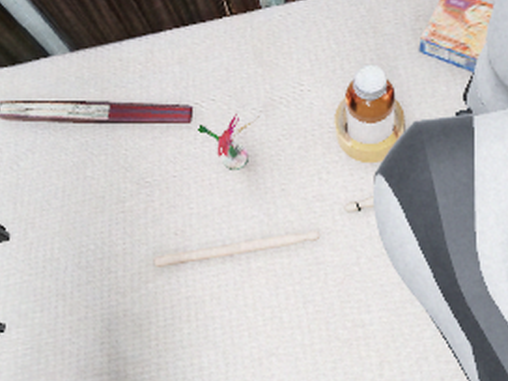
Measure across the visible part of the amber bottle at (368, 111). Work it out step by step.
Physical size ≈ 6.1 cm
Edges: (345, 111), (394, 111)
Apparent size = 394 - 345 = 49 px
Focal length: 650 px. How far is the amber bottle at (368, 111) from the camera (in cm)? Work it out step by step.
Depth = focal length * physical size / apparent size = 650 * 6.1 / 49 = 80.9 cm
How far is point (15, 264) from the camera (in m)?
0.963
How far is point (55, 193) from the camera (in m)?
1.002
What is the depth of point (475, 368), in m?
0.265
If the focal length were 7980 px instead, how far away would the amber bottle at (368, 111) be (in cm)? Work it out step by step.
Depth = focal length * physical size / apparent size = 7980 * 6.1 / 49 = 993.4 cm
